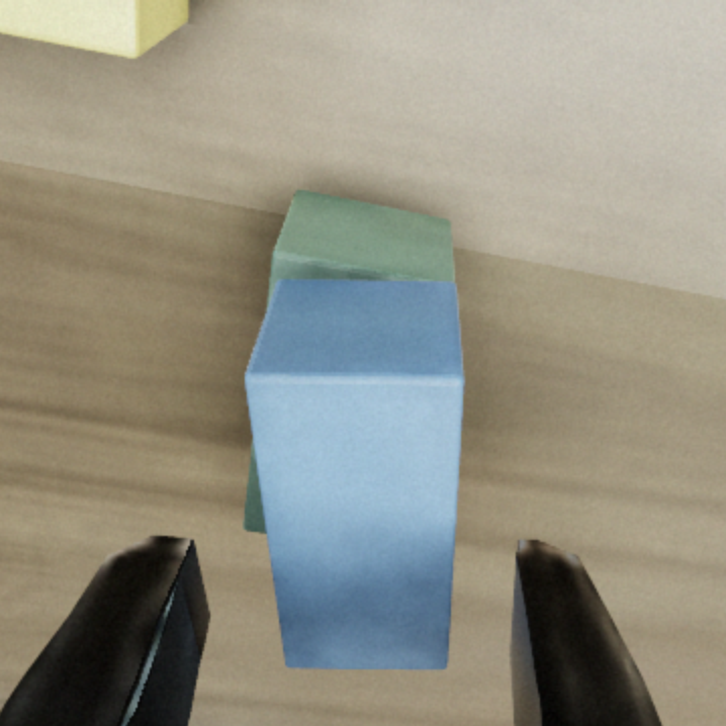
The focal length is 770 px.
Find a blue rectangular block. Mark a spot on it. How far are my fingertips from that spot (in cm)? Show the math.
Where the fingertips would meet: at (357, 579), depth ≈ 13.2 cm
Blue rectangular block: at (330, 407), depth ≈ 10.1 cm
Forward = object depth - fingertip depth = 10.1 - 13.2 = -3.1 cm
Right of the fingertips ≈ -0.1 cm
Down from the fingertips ≈ -3.0 cm
Straight-line distance = sqrt(forward^2 + right^2 + down^2) = sqrt((-3.1)^2 + (-0.1)^2 + (-3.0)^2) = 4.3 cm
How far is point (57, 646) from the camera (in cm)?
10.5
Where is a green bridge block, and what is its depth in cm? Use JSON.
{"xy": [407, 245], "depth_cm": 13.0}
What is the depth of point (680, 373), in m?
0.164
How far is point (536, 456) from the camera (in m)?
0.177
